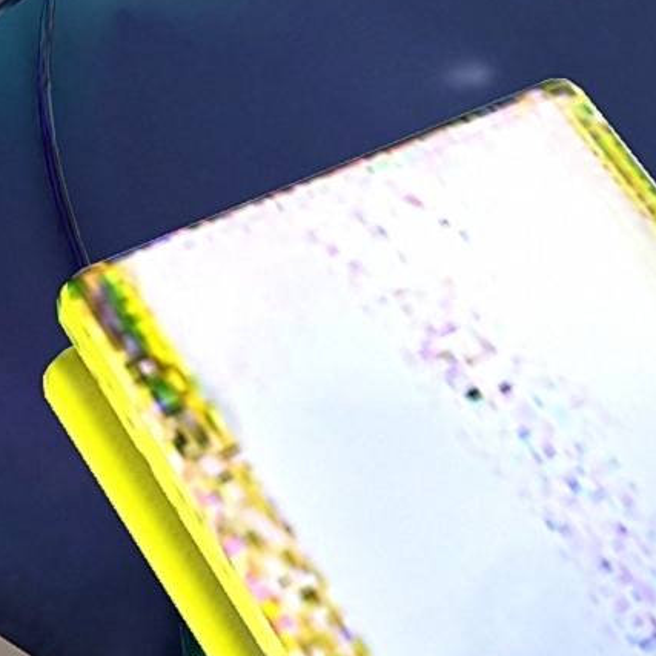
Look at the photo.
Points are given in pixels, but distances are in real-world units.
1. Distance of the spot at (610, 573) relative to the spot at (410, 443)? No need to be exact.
2 cm
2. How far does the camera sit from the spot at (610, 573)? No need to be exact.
11 cm
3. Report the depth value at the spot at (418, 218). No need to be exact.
12 cm
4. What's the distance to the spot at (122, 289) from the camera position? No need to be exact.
11 cm
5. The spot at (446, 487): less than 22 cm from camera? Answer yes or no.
yes
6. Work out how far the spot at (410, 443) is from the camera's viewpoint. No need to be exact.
11 cm
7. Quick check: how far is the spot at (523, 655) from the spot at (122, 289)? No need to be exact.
5 cm
